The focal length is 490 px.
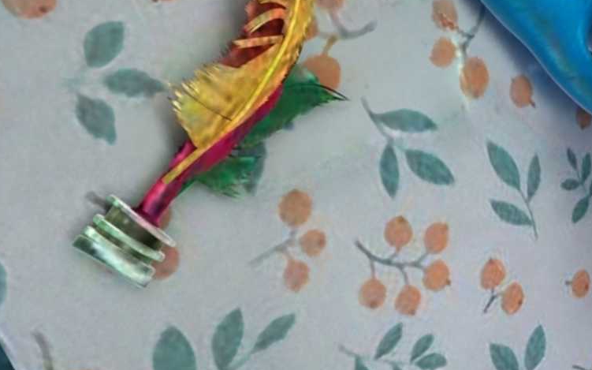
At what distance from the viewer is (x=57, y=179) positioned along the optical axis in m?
0.23

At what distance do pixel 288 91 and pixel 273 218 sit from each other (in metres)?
0.07

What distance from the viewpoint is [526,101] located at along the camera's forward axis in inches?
14.92

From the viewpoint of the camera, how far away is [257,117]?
255 millimetres

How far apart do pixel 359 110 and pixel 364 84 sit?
0.058 feet

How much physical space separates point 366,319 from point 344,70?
159 millimetres

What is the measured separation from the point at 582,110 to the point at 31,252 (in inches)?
16.24

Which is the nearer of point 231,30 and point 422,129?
point 231,30

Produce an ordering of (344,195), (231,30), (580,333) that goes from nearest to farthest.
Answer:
(231,30)
(344,195)
(580,333)

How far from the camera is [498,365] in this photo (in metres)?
0.37

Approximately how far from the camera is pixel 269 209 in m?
0.29

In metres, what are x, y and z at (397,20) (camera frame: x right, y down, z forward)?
(0.067, -0.108, 0.324)

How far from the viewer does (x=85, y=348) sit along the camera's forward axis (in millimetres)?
243

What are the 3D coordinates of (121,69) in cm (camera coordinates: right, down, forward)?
(-8.9, -5.9, 24.7)

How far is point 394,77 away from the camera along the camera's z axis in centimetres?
32.4

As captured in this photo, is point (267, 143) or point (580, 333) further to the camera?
point (580, 333)

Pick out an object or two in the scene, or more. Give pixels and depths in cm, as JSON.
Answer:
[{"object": "colourful feather toy", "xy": [270, 101], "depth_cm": 25.8}]

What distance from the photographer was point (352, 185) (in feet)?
1.02
